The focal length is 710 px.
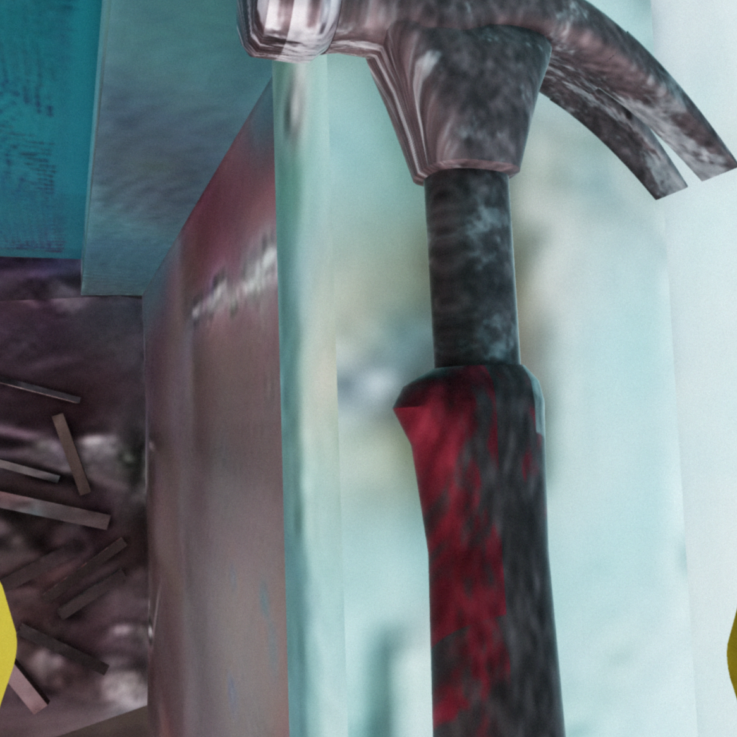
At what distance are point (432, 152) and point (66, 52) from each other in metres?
0.309

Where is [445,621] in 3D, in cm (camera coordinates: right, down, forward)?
(1.7, 5.7, 16.0)

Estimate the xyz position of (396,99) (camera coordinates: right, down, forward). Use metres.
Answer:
(0.007, -0.065, 0.172)

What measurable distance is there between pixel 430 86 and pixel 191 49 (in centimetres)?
18.8

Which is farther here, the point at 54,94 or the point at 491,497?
the point at 54,94

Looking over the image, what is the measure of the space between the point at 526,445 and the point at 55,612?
82.5 centimetres

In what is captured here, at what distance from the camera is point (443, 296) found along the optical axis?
0.167 meters

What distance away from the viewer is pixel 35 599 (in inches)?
32.17

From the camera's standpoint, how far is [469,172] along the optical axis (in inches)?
6.61

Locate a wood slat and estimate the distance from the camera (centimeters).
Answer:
(71, 653), 81.4 centimeters

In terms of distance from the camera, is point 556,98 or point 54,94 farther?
point 54,94

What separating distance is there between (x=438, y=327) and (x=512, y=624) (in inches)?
2.74

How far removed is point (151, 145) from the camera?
41.5 centimetres

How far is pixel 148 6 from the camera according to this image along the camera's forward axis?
274 millimetres

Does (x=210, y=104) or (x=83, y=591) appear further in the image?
(x=83, y=591)

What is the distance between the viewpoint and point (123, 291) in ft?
2.934

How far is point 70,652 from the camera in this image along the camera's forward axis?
32.01 inches

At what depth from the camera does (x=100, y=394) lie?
0.870 metres
